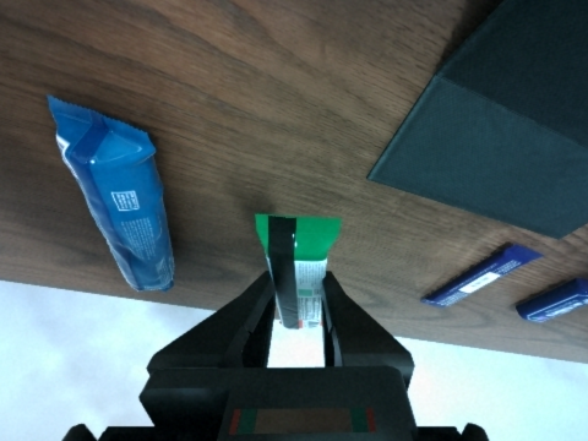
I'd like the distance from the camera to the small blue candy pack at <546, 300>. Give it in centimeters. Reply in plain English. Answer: That's 28.3 cm.
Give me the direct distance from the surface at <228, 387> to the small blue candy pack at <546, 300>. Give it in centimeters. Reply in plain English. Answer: Roughly 39.1 cm in a straight line.
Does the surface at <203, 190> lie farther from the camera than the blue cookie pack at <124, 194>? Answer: Yes
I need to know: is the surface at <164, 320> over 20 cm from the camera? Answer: Yes
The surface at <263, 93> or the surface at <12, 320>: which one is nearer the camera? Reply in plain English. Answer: The surface at <263, 93> is closer.
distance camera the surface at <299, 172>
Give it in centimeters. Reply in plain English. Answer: That's 18.3 cm.
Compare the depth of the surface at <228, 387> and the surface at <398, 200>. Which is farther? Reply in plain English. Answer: It would be the surface at <398, 200>.
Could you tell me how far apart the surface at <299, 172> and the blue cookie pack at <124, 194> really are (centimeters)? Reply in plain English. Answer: About 10.6 cm.
